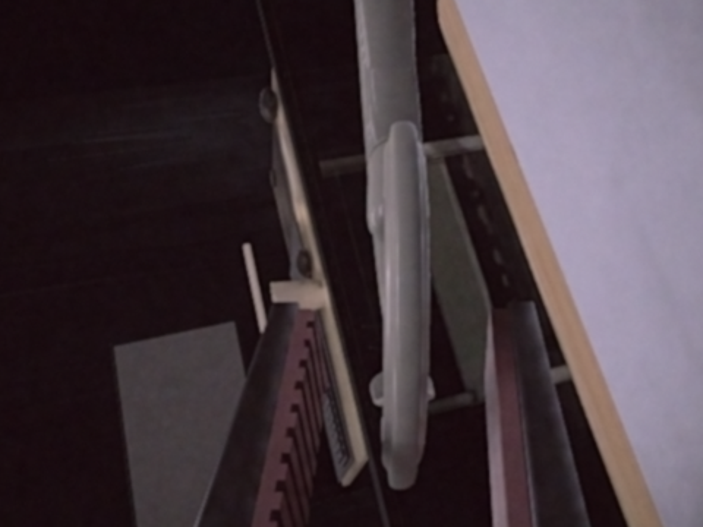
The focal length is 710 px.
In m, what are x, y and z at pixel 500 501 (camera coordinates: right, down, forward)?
(0.021, 0.032, 0.096)

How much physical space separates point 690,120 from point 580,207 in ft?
0.502

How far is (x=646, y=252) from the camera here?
18.37 inches

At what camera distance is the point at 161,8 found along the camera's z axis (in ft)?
5.997

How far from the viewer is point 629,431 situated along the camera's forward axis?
1.761ft

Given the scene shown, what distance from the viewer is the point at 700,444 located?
0.449m

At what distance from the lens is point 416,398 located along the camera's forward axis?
0.331ft

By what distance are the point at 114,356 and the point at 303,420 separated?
6.333 ft

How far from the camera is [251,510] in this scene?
0.092 metres

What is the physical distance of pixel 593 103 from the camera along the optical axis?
495 millimetres

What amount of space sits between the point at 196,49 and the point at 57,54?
320mm

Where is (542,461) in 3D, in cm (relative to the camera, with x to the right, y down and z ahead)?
(2.5, 2.6, 9.2)

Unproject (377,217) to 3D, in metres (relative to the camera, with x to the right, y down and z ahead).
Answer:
(0.006, -0.010, 0.146)

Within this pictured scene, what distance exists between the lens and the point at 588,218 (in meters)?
0.535

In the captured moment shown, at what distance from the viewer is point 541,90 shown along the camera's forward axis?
1.868 feet

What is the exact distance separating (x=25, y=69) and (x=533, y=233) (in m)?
1.505

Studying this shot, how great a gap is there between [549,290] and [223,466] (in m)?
0.605
